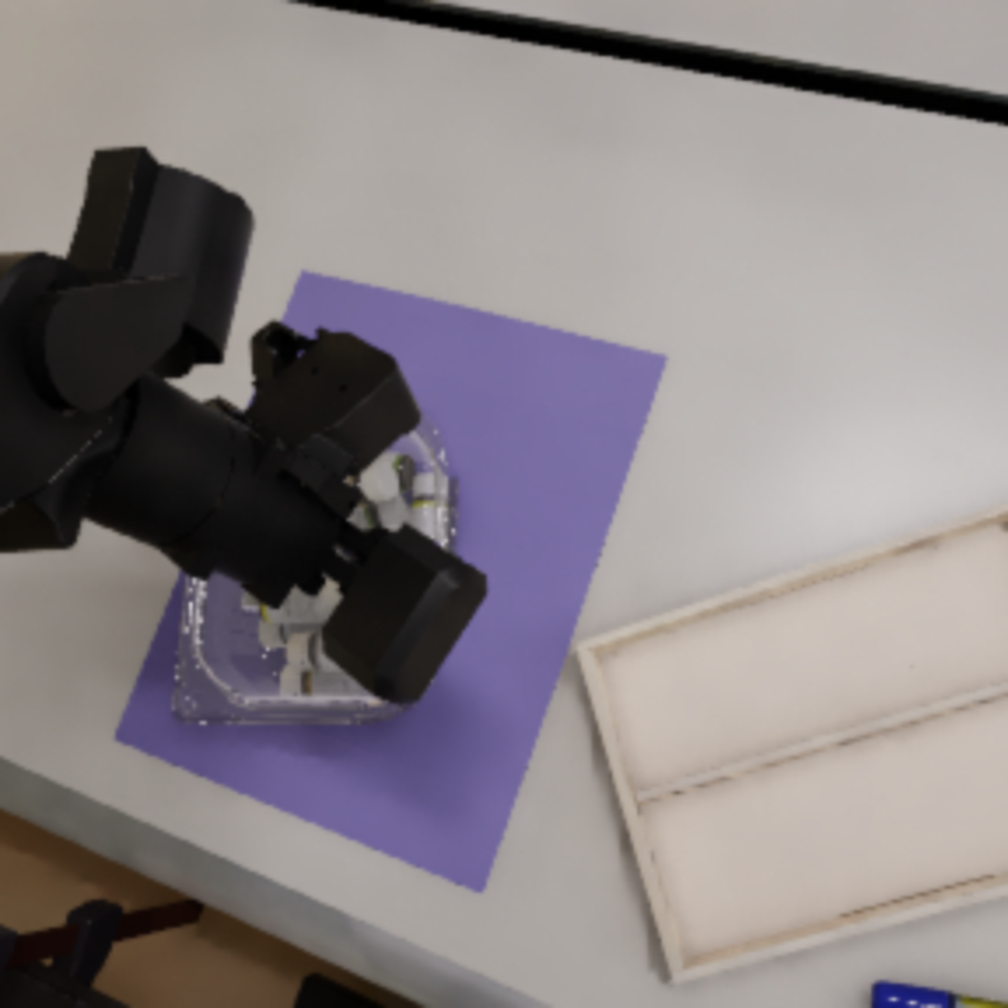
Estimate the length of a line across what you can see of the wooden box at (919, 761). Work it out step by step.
Real size ≈ 18.3 cm
Opposite edges: (856, 549), (962, 906)
Size in the image = √((962 − 856)² + (906 − 549)²) = 372 px
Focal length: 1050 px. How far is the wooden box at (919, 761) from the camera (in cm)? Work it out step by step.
Depth = focal length × real size / size in the image = 1050 × 18.3 / 372 = 51.7 cm
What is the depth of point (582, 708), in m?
0.601
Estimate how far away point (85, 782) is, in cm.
65.7
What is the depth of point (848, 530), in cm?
59.2
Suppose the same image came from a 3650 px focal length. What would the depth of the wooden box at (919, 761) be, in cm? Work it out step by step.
Depth = focal length × real size / size in the image = 3650 × 18.3 / 372 = 179.6 cm
